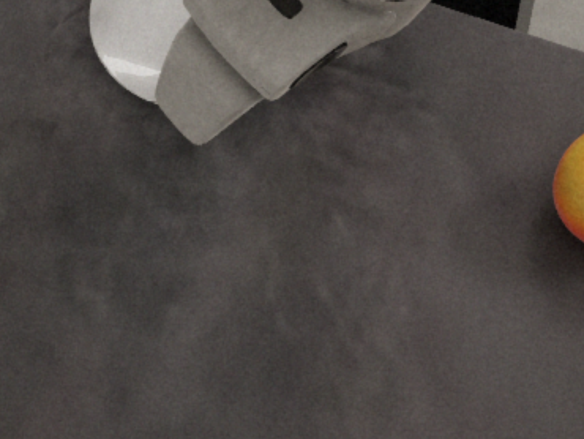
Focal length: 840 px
Depth-wise, the spot at pixel (139, 40) exceeds the spot at pixel (299, 395) by 9.4 cm.
Looking through the camera, the spot at pixel (169, 337) is about 49.8 cm away.
The distance from the camera to the spot at pixel (524, 280) is 48.1 cm.
Looking through the camera, the spot at pixel (185, 397) is about 48.4 cm away.
